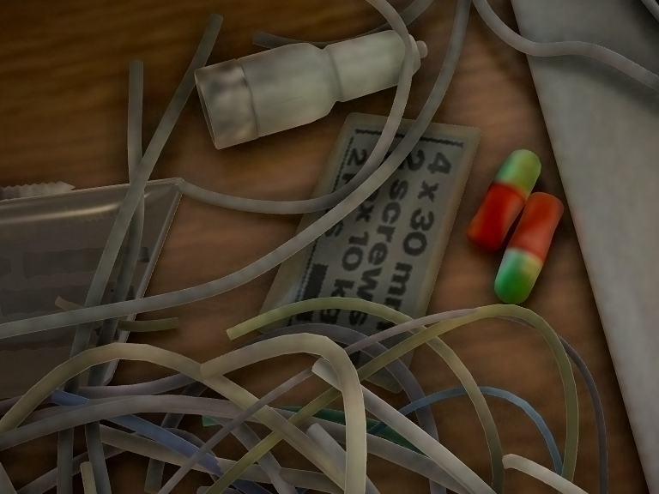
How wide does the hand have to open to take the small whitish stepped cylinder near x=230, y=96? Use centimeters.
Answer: 2.1
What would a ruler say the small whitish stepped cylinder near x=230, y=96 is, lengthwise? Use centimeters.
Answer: 5.7
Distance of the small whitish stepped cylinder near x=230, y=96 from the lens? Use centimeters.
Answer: 50.4
